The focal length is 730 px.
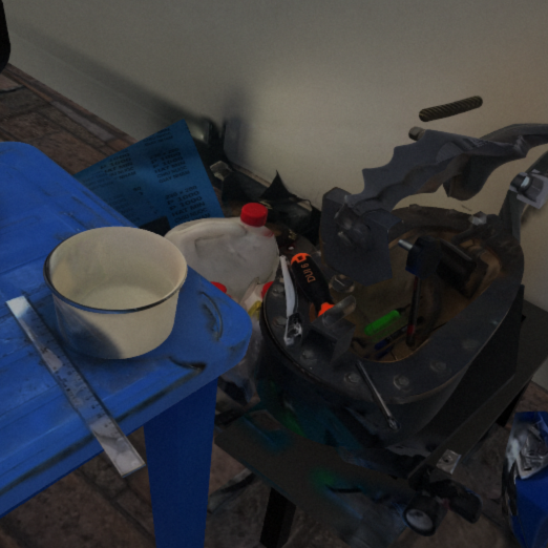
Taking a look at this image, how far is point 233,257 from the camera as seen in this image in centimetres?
125.3

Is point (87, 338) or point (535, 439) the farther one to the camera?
point (535, 439)

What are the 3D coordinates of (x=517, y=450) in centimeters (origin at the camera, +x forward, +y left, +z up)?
(98.4, -33.1, -24.1)

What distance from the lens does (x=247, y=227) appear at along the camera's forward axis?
128.7 cm

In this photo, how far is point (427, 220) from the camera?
1.108 meters

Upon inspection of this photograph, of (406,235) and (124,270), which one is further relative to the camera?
(406,235)

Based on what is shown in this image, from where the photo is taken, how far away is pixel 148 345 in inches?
24.74

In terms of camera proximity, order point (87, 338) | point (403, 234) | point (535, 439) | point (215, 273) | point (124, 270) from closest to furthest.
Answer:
point (87, 338)
point (124, 270)
point (535, 439)
point (403, 234)
point (215, 273)

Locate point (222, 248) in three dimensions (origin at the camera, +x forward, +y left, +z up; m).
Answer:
(1.248, 0.089, 0.044)

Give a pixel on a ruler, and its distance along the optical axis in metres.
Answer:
(108, 426), 0.571 metres

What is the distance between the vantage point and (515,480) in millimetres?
948

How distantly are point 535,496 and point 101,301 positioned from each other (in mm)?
630

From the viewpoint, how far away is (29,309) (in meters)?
0.661

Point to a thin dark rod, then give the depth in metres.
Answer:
(417, 282), 1.081 metres

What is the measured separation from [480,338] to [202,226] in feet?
1.772

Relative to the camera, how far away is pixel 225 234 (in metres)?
1.260

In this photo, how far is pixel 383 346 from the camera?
1.015 m

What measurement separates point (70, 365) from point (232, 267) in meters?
0.655

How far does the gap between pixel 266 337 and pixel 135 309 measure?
1.012 feet
